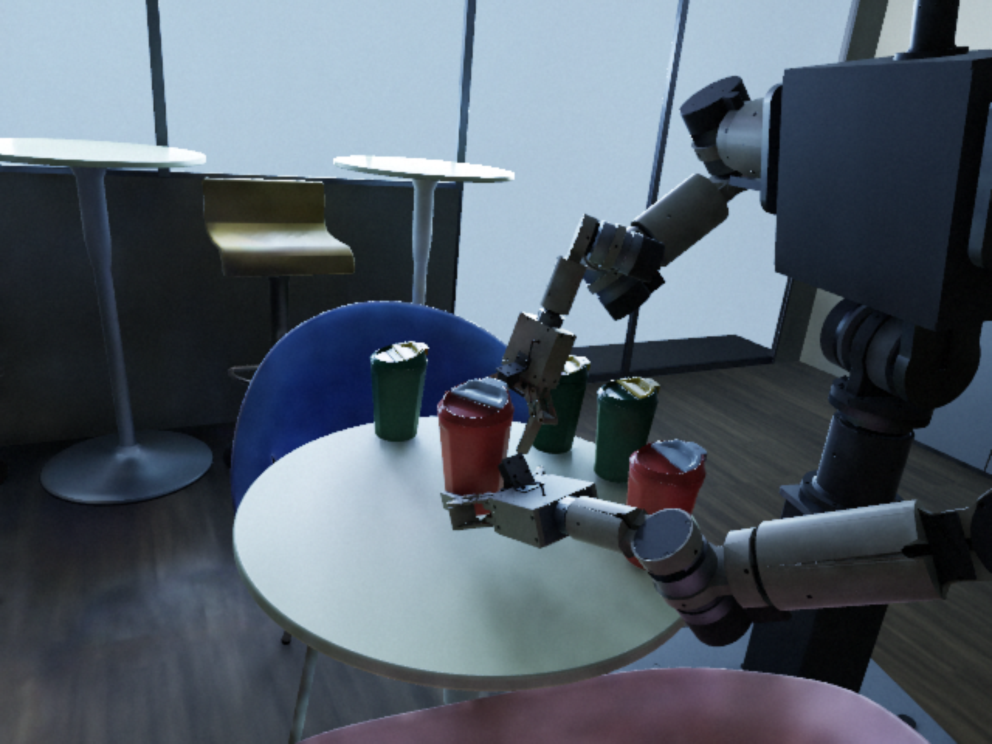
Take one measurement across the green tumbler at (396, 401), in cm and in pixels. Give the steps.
True span ≈ 7.5 cm
Endpoints: (372, 401), (421, 402)
Span in the image = √((421 - 372)² + (402 - 401)²) = 49 px
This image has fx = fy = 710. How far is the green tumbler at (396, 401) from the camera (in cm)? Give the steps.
Distance from the camera = focal length × true span / span in the image = 710 × 7.5 / 49 = 108.7 cm
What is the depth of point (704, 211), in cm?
118.8
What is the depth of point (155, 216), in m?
2.33
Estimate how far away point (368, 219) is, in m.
2.65
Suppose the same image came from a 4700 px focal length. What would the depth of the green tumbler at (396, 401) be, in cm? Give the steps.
Distance from the camera = focal length × true span / span in the image = 4700 × 7.5 / 49 = 719.4 cm
